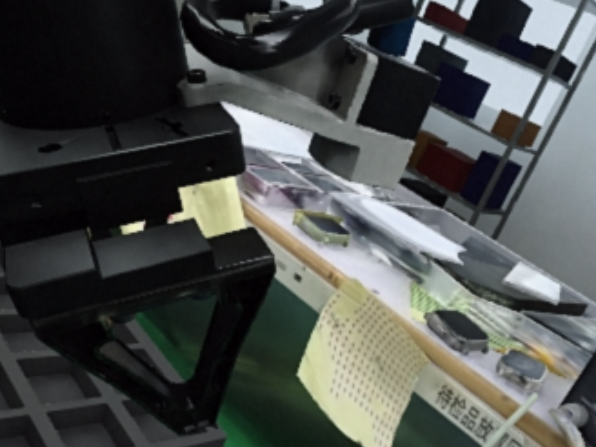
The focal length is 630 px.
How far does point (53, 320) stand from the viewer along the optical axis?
0.521 feet

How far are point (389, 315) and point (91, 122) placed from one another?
1.173 feet

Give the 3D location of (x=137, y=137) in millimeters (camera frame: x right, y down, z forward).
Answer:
(-41, -22, 174)

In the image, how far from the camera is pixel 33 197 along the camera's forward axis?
16.7cm

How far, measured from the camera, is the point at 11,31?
172 mm

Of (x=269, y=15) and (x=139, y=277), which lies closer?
(x=139, y=277)

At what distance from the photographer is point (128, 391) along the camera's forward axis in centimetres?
19.0

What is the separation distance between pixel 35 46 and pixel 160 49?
3.1 cm

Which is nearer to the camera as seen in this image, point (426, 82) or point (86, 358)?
point (86, 358)

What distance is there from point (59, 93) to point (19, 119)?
1.6 centimetres

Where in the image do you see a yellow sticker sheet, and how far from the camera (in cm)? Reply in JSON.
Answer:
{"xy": [351, 353], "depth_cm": 53.3}

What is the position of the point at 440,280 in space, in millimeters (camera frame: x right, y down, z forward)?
(131, 52, 563)

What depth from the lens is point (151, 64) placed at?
0.608ft

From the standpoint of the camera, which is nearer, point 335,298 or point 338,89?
point 338,89

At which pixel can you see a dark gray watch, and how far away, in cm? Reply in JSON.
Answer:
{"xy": [462, 340], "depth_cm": 47.1}

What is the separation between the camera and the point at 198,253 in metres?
0.165

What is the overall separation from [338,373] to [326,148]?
1.129 ft

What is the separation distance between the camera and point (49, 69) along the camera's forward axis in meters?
0.175

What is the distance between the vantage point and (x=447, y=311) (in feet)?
1.665
